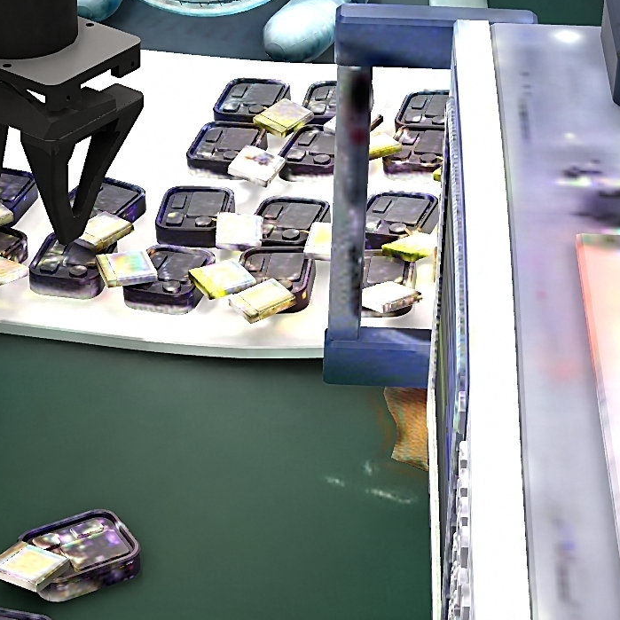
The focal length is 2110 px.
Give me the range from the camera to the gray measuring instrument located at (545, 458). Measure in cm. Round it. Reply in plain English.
Estimated at 56 centimeters.
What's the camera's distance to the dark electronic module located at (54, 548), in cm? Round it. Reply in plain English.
Approximately 95 centimeters.
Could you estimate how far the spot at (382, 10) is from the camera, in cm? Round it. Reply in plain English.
Depth: 80 centimeters.
